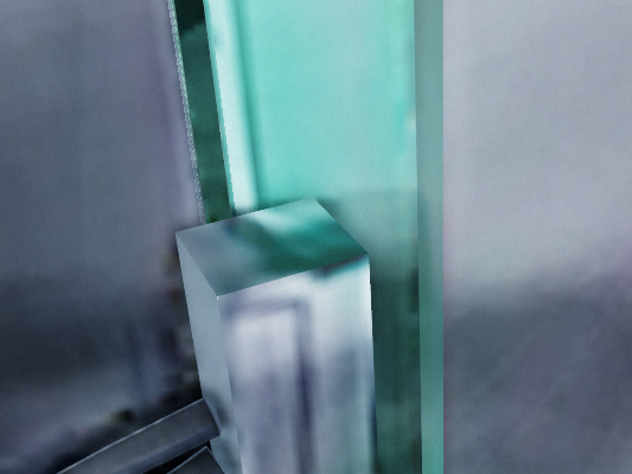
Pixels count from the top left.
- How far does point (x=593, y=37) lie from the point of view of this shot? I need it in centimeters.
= 7.4
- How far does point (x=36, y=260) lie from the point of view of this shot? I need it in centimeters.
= 8.3
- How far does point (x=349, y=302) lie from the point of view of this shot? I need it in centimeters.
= 7.9
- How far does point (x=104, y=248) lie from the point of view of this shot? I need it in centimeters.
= 8.4
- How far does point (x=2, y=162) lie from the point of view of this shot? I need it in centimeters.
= 7.8
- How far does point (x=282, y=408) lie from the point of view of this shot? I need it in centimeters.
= 8.2
